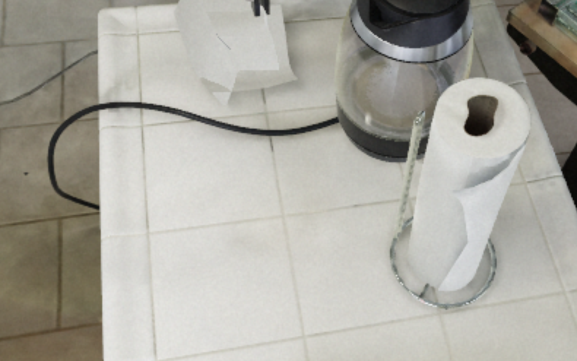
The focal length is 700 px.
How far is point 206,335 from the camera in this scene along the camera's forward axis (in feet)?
2.54

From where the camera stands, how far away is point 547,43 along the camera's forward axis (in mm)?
1266

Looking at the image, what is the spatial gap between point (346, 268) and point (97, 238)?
1.21 m

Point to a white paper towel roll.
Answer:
(449, 196)

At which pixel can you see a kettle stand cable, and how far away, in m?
(57, 189), 1.075 m

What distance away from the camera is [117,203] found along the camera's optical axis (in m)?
0.86

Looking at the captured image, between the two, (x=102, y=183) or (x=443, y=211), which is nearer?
(x=443, y=211)

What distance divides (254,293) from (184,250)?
96 mm

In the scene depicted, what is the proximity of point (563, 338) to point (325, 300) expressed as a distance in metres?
0.27

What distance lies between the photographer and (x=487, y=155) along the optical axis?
55.1cm

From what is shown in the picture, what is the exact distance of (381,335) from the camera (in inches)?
30.24

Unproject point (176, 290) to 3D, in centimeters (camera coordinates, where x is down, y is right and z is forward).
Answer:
(12.1, -12.1, 80.4)

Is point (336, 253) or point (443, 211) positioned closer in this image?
point (443, 211)

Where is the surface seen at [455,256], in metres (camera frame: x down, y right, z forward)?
(0.079, 0.172, 0.712)

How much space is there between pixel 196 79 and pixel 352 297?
1.202 ft

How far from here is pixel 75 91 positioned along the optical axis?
213.9 centimetres

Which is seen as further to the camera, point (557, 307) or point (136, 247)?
point (136, 247)

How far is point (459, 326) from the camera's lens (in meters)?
0.77

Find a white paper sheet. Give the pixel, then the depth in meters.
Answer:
[247,54], 0.897 meters

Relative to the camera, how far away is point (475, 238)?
667 millimetres
